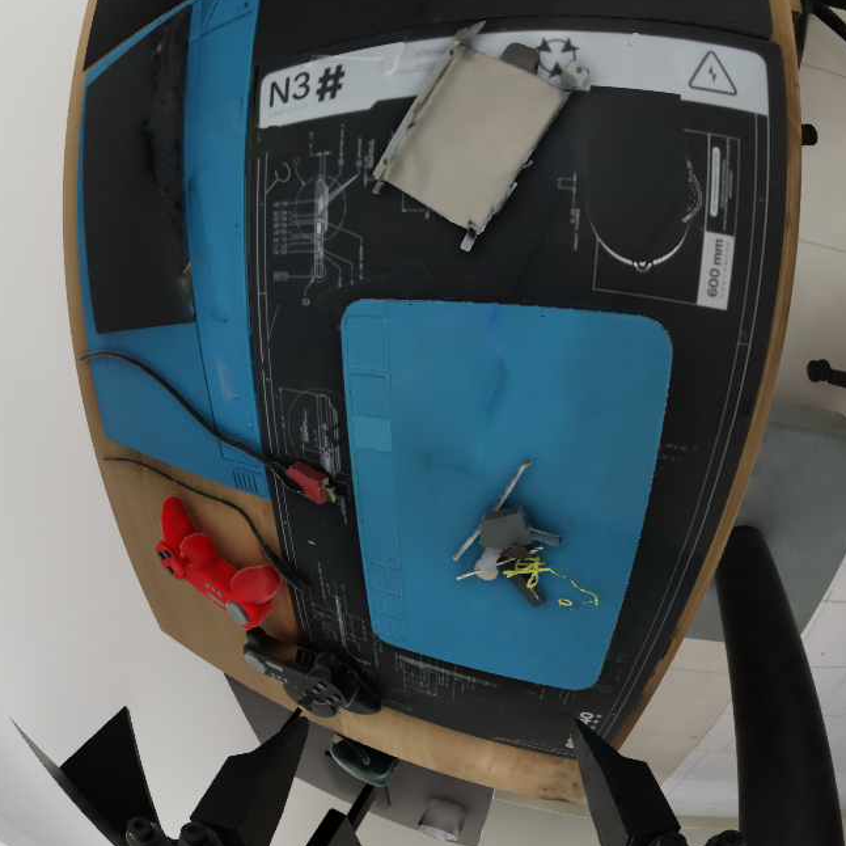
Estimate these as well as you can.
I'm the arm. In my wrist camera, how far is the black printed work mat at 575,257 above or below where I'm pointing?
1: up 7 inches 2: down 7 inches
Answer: 1
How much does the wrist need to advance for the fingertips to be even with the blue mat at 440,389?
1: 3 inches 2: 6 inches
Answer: 2
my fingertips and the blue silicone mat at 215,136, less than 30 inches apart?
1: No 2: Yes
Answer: 2
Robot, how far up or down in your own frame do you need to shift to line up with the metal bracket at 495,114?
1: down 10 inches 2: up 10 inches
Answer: 2
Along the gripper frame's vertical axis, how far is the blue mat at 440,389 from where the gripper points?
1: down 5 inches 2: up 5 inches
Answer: 2
